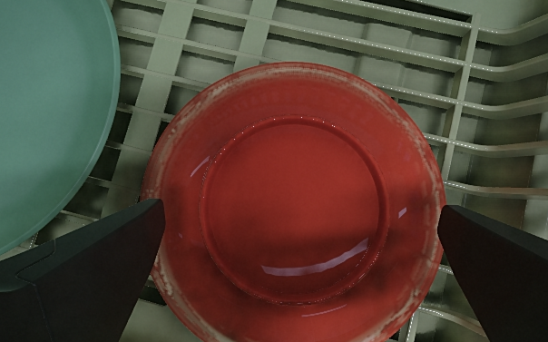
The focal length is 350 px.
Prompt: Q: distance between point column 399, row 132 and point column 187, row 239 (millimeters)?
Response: 92 mm

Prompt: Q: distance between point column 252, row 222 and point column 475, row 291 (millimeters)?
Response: 70 mm

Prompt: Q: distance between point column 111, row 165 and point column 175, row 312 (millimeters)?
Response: 90 mm

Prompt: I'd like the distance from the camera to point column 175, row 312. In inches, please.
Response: 6.4 in

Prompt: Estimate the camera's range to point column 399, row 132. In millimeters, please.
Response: 138 mm

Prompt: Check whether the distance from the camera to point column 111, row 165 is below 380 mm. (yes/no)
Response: yes

